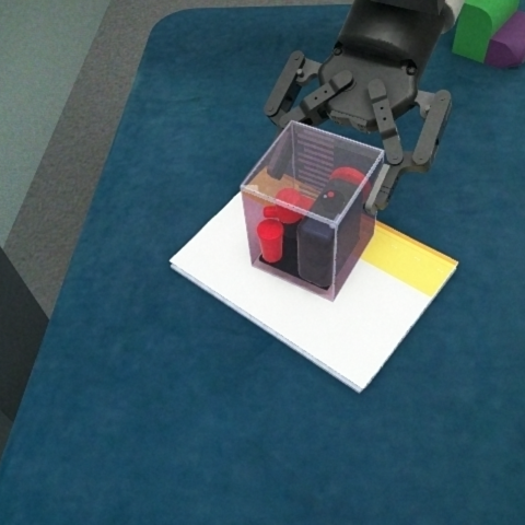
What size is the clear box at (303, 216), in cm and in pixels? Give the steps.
Actual span ≈ 13.1 cm
Opposite edges: (277, 277), (340, 135)
Span in pixels = √((340 - 277)² + (277 - 135)²) = 155 px
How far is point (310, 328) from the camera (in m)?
0.52
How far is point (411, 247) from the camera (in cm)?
55.4
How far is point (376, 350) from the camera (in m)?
0.50
